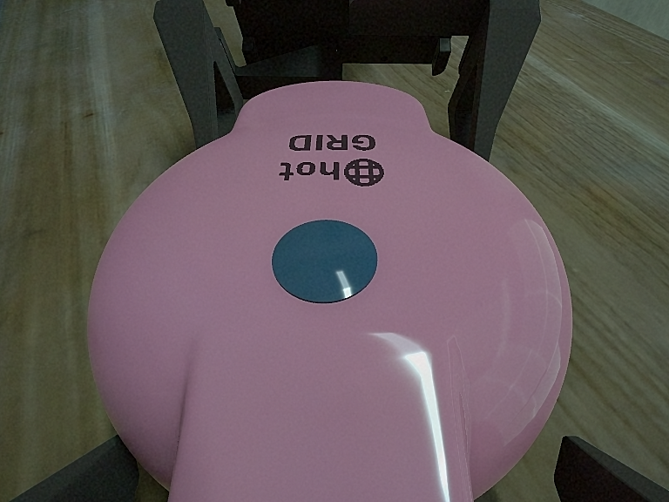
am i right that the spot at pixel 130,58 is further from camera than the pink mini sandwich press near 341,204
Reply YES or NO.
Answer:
YES.
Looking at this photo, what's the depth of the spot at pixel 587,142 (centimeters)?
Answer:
23.9
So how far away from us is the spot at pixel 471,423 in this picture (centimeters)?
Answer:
7.6
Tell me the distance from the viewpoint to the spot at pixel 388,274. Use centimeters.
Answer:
8.7
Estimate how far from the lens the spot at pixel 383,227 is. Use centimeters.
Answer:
9.5
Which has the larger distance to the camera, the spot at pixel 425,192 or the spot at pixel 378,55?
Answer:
spot at pixel 378,55
